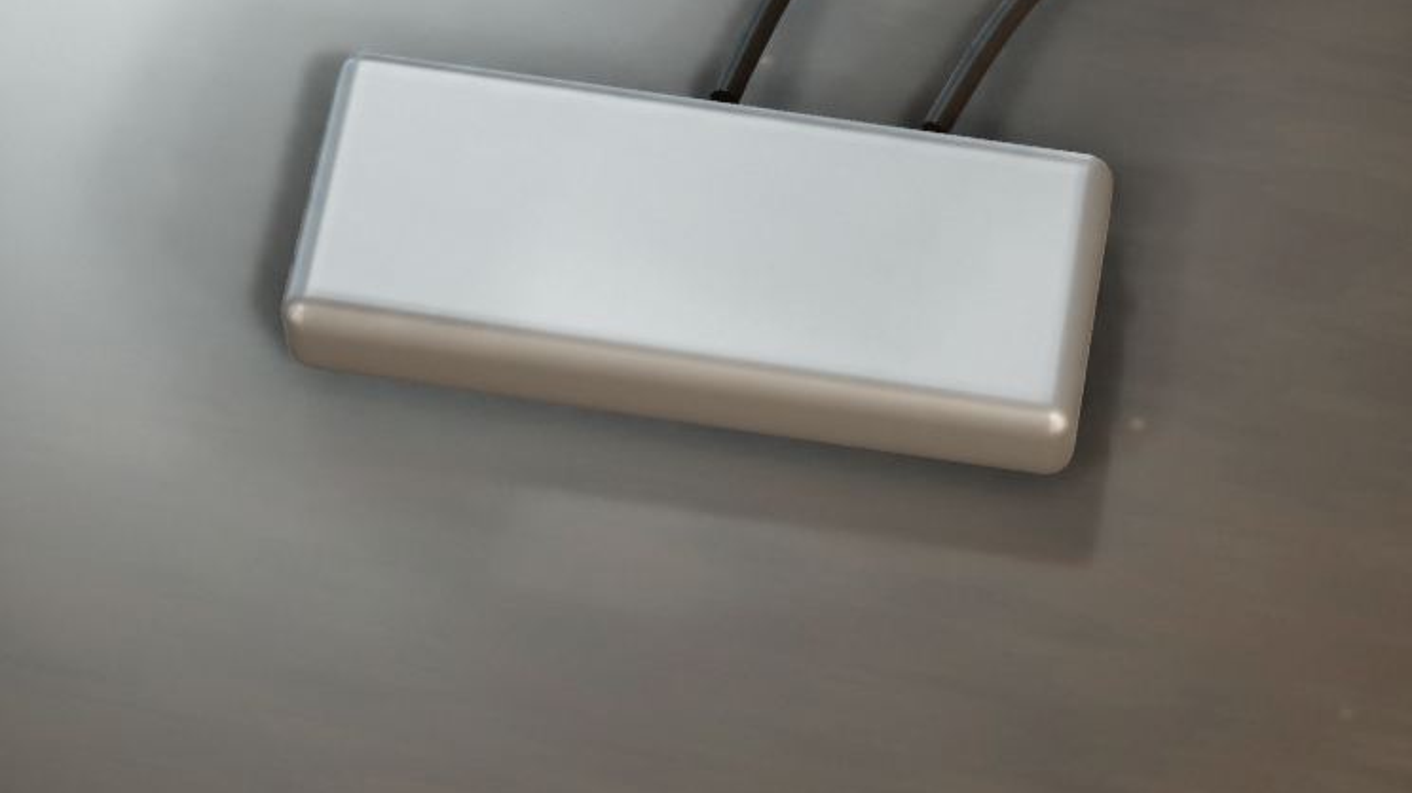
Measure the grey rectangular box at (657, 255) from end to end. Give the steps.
Physical size ≈ 10.9 cm
Edges: (305, 204), (1092, 318)
Size in pixels = √((1092 - 305)² + (318 - 204)²) = 795 px
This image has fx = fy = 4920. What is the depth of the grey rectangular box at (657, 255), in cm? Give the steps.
Distance from the camera = focal length · physical size / size in pixels = 4920 · 10.9 / 795 = 67.5 cm
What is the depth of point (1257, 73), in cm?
71.1
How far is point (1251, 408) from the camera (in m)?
0.686
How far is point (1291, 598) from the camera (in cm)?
67.2
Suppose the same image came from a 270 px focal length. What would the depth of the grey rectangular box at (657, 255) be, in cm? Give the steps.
Distance from the camera = focal length · physical size / size in pixels = 270 · 10.9 / 795 = 3.7 cm
